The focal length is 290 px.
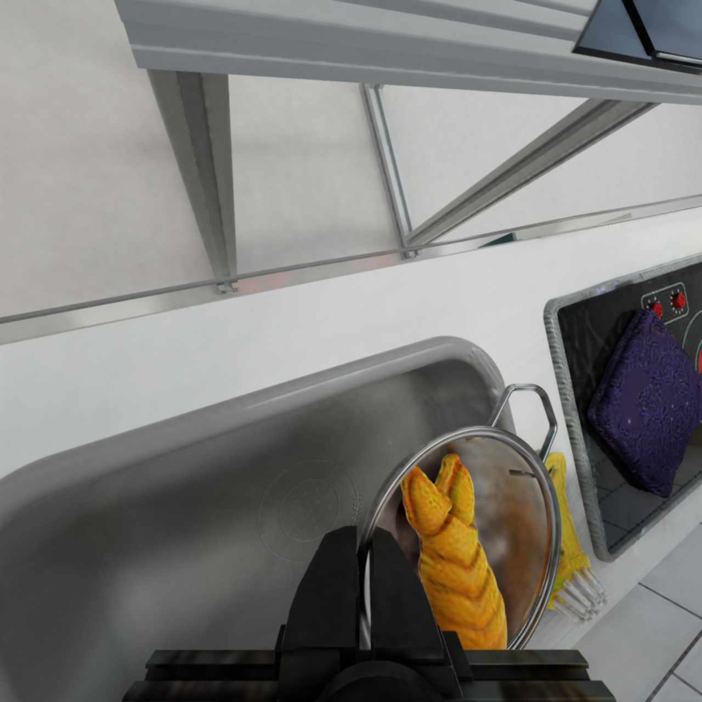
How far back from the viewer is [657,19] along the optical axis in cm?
14.4

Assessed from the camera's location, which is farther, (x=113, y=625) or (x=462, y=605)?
(x=113, y=625)

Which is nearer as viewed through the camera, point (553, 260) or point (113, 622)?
point (113, 622)

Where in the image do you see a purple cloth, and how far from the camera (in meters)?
(653, 407), 0.210 meters

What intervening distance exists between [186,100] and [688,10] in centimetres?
28.4

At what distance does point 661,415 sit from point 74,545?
0.366m

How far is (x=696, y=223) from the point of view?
0.268 meters

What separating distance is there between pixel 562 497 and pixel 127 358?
25.2 centimetres

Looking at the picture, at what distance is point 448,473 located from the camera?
0.128 m

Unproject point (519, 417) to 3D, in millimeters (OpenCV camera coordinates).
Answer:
(106, 42, 183)

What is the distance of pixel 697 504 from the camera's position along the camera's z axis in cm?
25.6

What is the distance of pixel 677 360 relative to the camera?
0.729ft

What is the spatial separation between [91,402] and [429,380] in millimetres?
183

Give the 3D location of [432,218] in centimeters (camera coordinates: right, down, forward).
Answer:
(17.5, -28.6, 62.5)

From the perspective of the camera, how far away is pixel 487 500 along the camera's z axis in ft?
0.463

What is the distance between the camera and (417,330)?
158 mm

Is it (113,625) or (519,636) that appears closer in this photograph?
(519,636)

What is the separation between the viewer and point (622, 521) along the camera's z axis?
0.211 meters
